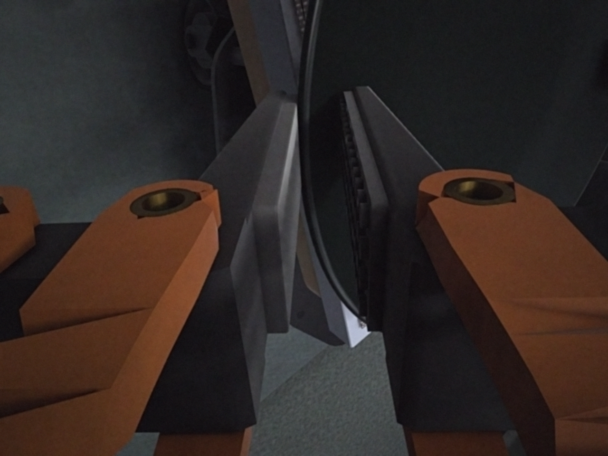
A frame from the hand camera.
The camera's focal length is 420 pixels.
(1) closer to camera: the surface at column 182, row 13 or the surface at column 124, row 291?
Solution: When the surface at column 182, row 13 and the surface at column 124, row 291 are compared by distance to the camera, the closer is the surface at column 124, row 291.
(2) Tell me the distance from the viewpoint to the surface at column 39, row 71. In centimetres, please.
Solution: Along the camera's viewing axis, the surface at column 39, row 71 is 60.8 cm out.
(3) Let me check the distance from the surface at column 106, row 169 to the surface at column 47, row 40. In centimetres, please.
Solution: Measured in 3D, the distance from the surface at column 106, row 169 to the surface at column 47, row 40 is 20.7 cm.
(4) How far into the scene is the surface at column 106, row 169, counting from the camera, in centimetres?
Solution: From the lens, the surface at column 106, row 169 is about 71.5 cm away.
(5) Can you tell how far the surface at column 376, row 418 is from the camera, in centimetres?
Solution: The distance between the camera and the surface at column 376, row 418 comes out to 173.7 cm.
